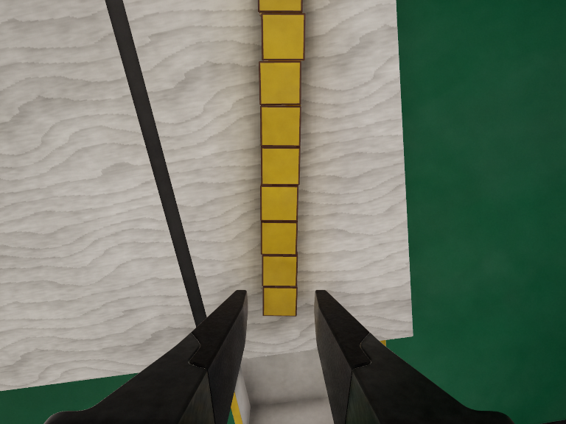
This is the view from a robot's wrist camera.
Length of the straight line joining the yellow block near x=279, y=301 and the spot at x=334, y=386 (millimetres)? -> approx. 50 mm
depth check: the yellow block near x=279, y=301 beyond the spot at x=334, y=386? True or false? -> true
Could you figure out which of the spot at x=319, y=253 and the spot at x=536, y=224 is farther away? -> the spot at x=536, y=224
The spot at x=221, y=316 is how far from the spot at x=536, y=224 (millimetres)? -> approx. 234 mm
Depth reading at the spot at x=373, y=322 (millimetres)? -> approx. 183 mm
Which one is more distant from the lens: the spot at x=384, y=115 or the spot at x=103, y=308? -> the spot at x=103, y=308
